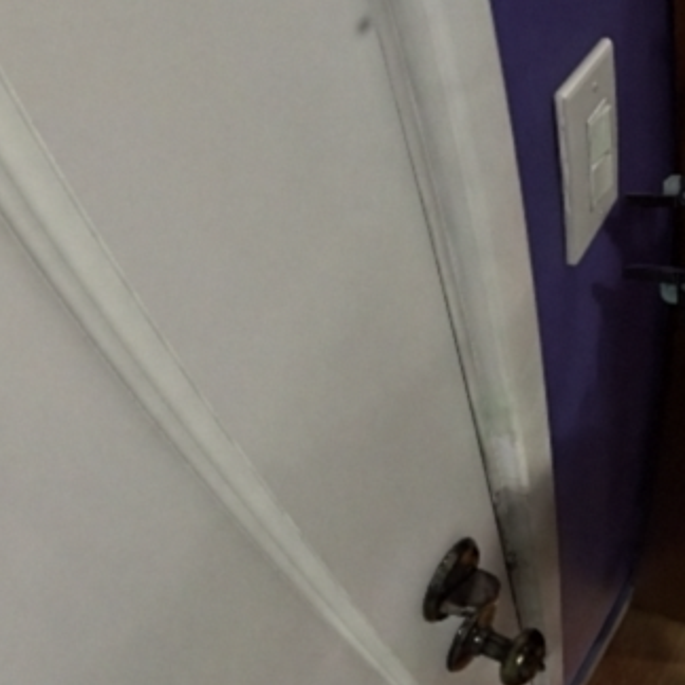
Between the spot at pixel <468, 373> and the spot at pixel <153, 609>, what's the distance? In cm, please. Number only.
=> 20.0
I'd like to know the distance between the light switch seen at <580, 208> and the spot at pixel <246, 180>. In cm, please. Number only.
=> 26.5
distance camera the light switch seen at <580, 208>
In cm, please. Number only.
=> 39.8
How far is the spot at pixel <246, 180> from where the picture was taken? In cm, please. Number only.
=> 20.0
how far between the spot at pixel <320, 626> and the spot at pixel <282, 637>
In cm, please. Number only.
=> 3.3
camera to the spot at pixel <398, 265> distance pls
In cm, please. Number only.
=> 27.7
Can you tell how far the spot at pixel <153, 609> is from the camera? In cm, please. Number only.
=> 24.2
